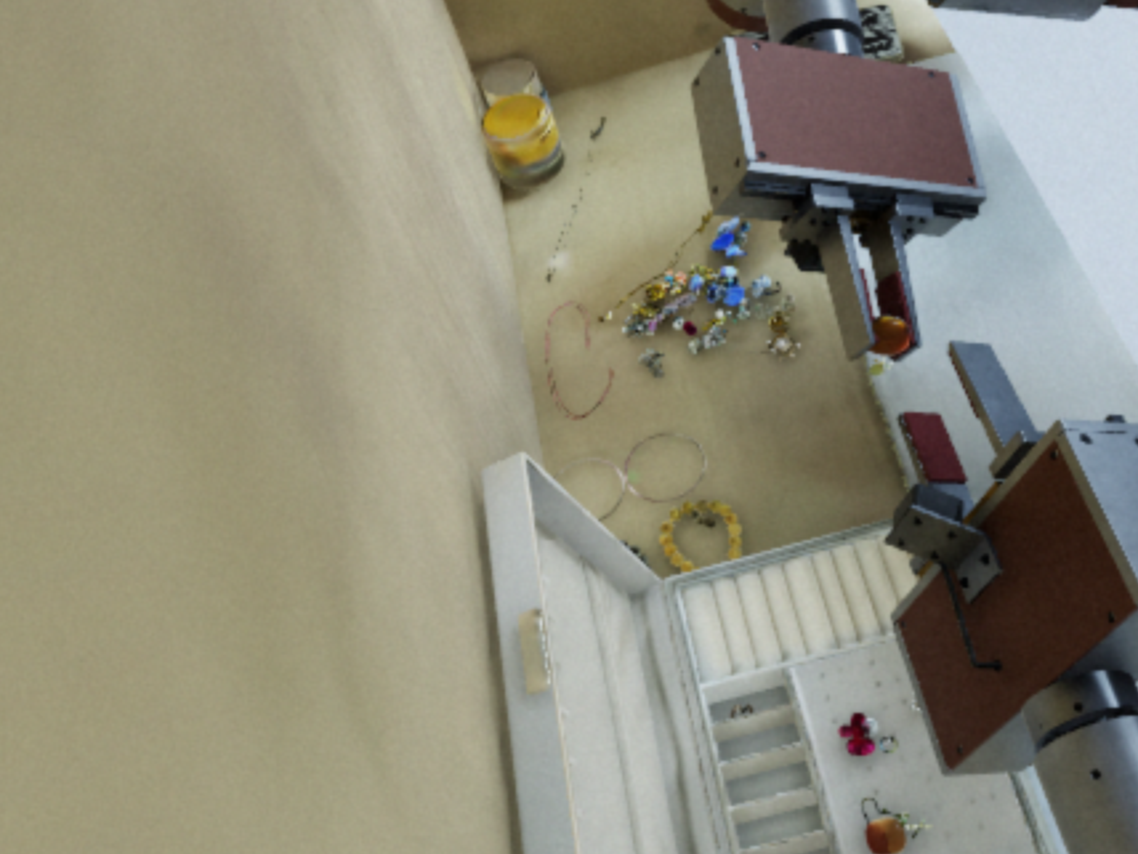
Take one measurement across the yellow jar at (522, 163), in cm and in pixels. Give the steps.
Real span ~ 6.2 cm
Edge pixels: (500, 174), (563, 145)
Apparent span = sqrt((563 - 500)**2 + (174 - 145)**2) = 69 px
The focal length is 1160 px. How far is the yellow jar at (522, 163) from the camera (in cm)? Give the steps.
Depth = focal length * real span / apparent span = 1160 * 6.2 / 69 = 104.2 cm
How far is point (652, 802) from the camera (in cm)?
62.0
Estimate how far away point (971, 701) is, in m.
0.50
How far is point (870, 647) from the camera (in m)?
0.67
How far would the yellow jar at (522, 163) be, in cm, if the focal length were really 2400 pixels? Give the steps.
Depth = focal length * real span / apparent span = 2400 * 6.2 / 69 = 215.7 cm
